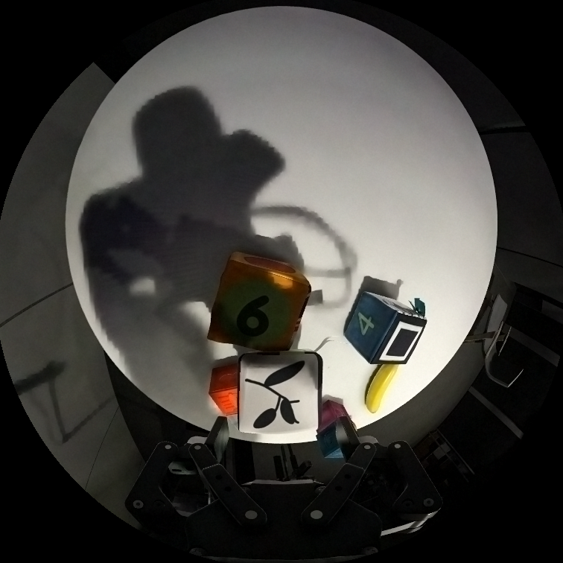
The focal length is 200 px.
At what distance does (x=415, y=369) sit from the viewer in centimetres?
37.9

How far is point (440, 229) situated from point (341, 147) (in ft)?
0.78

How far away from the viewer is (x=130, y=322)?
0.23 meters

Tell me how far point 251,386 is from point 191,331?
135 millimetres

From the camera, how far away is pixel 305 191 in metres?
0.22

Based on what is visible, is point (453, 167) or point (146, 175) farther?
point (453, 167)

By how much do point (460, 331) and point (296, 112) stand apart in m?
0.64

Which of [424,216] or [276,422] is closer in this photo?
[276,422]

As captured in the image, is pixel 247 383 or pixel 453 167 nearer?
pixel 247 383

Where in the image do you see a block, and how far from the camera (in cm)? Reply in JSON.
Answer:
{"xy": [390, 331], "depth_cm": 20.9}

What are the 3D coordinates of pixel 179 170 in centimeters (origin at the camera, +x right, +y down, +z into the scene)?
(-12.1, -13.0, 18.8)

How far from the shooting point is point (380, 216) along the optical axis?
249 millimetres

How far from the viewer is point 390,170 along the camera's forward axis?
23.1cm

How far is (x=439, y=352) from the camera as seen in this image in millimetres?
387

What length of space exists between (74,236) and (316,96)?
0.40 meters

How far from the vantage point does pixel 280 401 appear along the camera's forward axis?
0.15m

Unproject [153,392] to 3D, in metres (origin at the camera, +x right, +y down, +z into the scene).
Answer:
(-0.231, 0.202, 0.268)

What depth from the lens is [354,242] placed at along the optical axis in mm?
253
